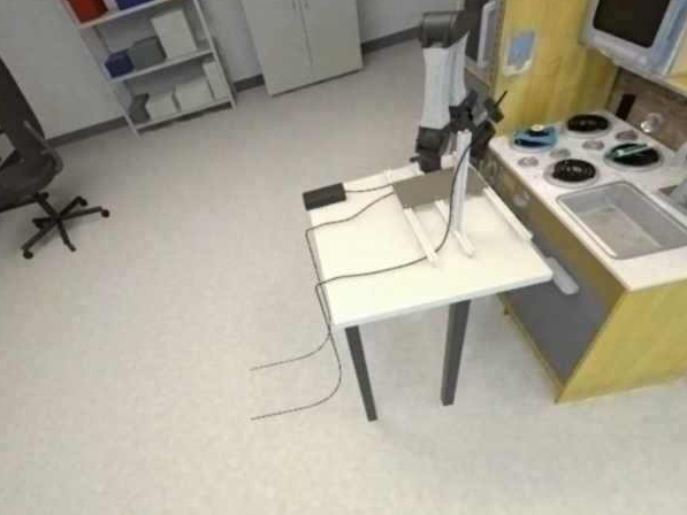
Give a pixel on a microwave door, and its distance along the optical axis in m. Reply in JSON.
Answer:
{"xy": [641, 29], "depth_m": 1.015}

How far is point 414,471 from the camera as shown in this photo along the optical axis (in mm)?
1172

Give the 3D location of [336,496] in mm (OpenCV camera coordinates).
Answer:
(-36, 782, 1140)

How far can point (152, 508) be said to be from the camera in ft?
3.79

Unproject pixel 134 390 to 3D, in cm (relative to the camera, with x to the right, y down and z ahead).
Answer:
(-95.8, 60.4, 150.6)

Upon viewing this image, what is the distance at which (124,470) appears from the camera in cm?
125.8

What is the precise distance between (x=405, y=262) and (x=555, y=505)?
84.1 cm

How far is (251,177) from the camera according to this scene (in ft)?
8.65

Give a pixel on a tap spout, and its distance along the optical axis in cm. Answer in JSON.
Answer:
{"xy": [679, 155], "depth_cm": 90.8}

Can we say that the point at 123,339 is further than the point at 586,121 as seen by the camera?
Yes

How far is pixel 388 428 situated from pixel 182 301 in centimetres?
122.8

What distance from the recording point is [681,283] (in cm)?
88.7

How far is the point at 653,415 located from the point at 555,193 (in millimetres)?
773

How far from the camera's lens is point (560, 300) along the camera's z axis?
112.8 centimetres

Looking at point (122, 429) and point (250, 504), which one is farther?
point (122, 429)

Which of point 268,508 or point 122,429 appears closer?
point 268,508

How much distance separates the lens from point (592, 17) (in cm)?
113.9

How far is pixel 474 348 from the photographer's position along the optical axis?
146.3 centimetres

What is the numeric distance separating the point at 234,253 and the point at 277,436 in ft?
3.64
